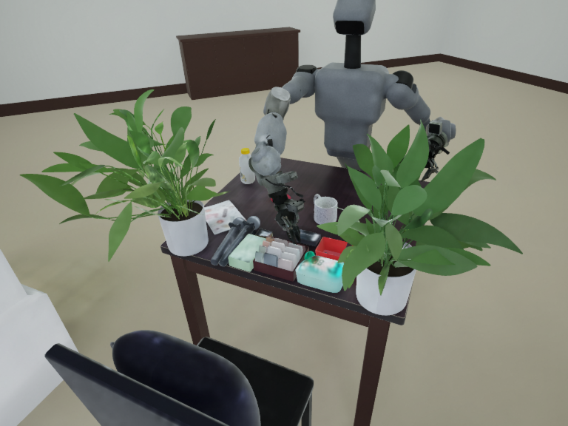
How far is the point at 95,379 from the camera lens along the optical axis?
2.341 ft

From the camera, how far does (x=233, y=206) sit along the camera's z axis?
1562mm

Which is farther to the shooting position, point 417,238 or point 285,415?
point 285,415

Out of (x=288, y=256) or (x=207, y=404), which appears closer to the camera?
(x=207, y=404)

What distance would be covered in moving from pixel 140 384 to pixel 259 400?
55.8 cm

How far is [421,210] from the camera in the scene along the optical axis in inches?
35.67

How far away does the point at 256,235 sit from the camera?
134.3cm

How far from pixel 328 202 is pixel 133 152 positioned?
2.517 feet

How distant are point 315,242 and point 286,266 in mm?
196

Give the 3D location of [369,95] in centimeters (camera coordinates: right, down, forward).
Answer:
(36.1, -49.9, 153.5)

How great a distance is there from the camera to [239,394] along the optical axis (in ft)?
2.607

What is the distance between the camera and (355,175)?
961 millimetres

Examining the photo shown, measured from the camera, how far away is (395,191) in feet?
3.391

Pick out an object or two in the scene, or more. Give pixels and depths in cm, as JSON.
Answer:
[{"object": "peace lily", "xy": [389, 259], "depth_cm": 103.5}, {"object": "grey microphone", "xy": [251, 222], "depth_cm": 137.9}, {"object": "reddish-brown tray", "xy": [291, 276], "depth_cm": 117.2}]

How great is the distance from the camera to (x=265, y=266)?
1.197 meters

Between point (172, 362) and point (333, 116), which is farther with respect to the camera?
point (333, 116)

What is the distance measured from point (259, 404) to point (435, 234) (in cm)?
75.1

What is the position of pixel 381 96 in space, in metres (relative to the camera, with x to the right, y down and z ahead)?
(0.414, -0.496, 1.547)
